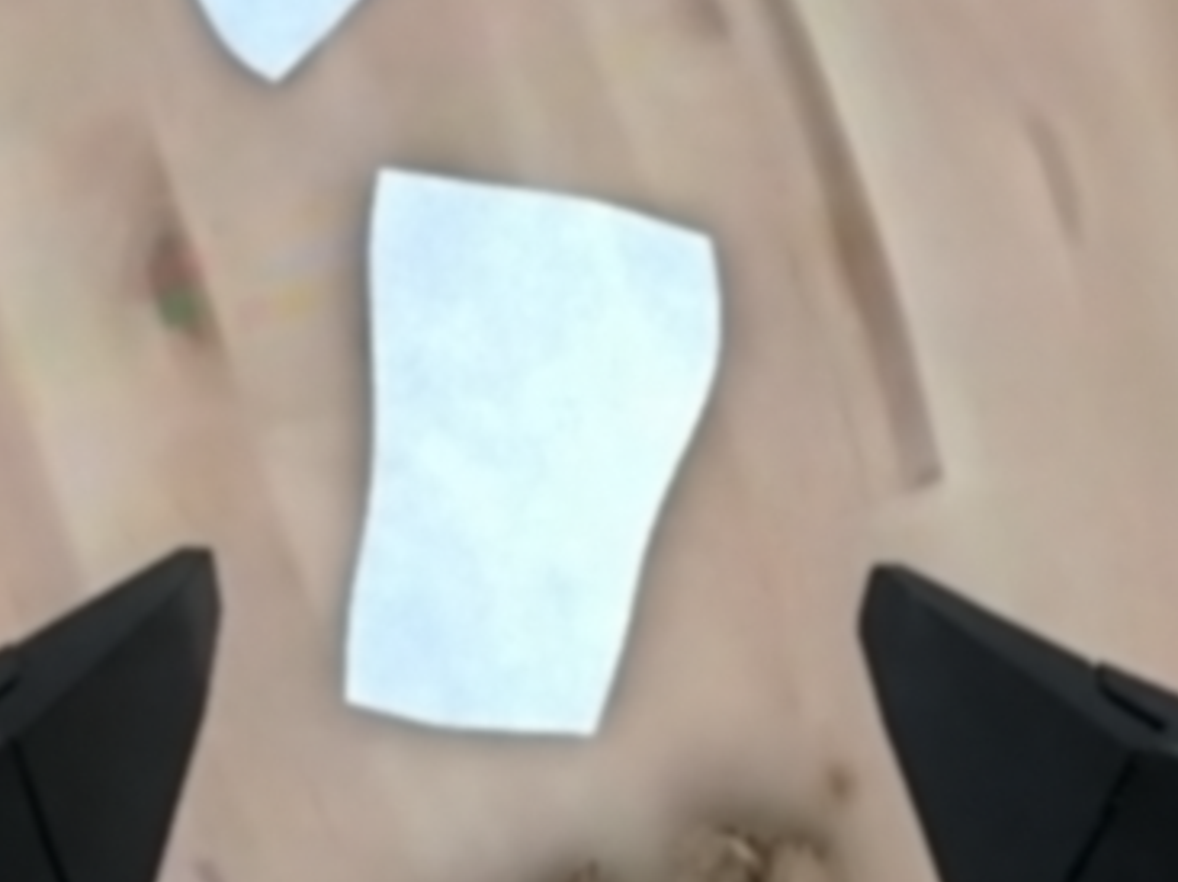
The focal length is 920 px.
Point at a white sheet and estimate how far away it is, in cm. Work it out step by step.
Location: (486, 585)
Edge pixels: (518, 731), (549, 196)
Apparent size = sqrt((549 - 518)^2 + (731 - 196)^2) = 536 px
True size ≈ 10.3 cm
Depth = focal length * true size / apparent size = 920 * 10.3 / 536 = 17.7 cm
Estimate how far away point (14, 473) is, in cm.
17.6
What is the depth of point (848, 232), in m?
0.168
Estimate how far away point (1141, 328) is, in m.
0.170
